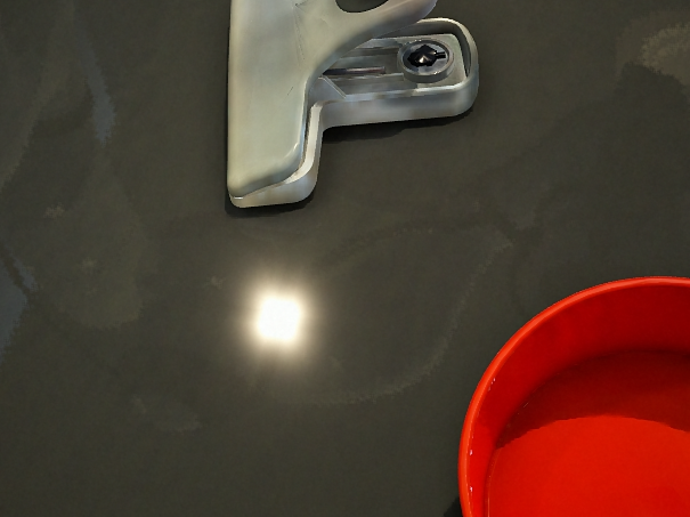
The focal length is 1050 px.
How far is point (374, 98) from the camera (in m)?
0.294
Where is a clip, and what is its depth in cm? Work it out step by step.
Location: (327, 71)
Edge pixels: (228, 94), (475, 45)
Apparent size = √((475 − 228)² + (94 − 45)²) = 252 px
True size ≈ 7.3 cm
Distance from the camera = focal length × true size ÷ apparent size = 1050 × 7.3 ÷ 252 = 30.4 cm
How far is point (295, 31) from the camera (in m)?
0.301
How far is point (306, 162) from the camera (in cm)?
28.1
